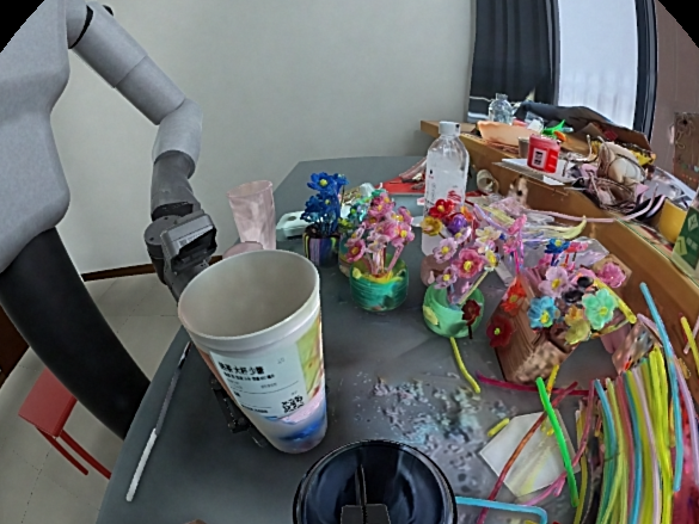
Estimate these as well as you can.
> What's the distance from the claw tips to the green pot @ (449, 294)?
0.260 metres
> You're looking through the wrist camera. How would you move to aim straight at the drink cup @ (263, 302)?
left by 0.070 metres / up by 0.098 metres
> Tell me if the striped pot @ (324, 252) is further right than the fingers. True or false?
false
> What horizontal-and-vertical displacement aligns the gripper with the glass bottle @ (682, 262)?
right by 0.365 metres / up by 0.141 metres
> State the up/down offset of the striped pot @ (324, 252) from the gripper's pointing line in the gripper frame.
up by 0.190 metres
> What's the fingertip-to-target distance if the target is the thin stick @ (138, 474)?
0.252 metres
> Say the depth of the striped pot @ (324, 252).
0.452 metres
